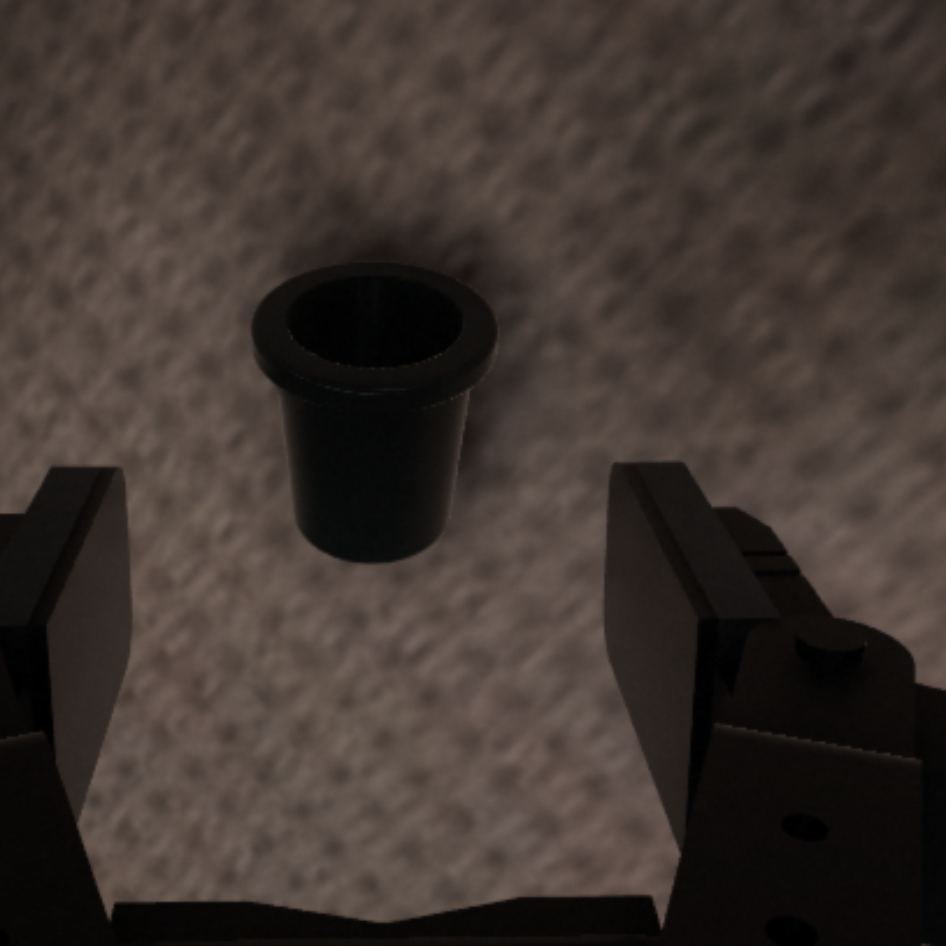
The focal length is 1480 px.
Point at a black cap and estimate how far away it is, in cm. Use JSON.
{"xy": [345, 387], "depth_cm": 16.5}
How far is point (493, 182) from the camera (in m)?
0.184
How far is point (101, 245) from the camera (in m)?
0.212
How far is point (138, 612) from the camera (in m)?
0.232
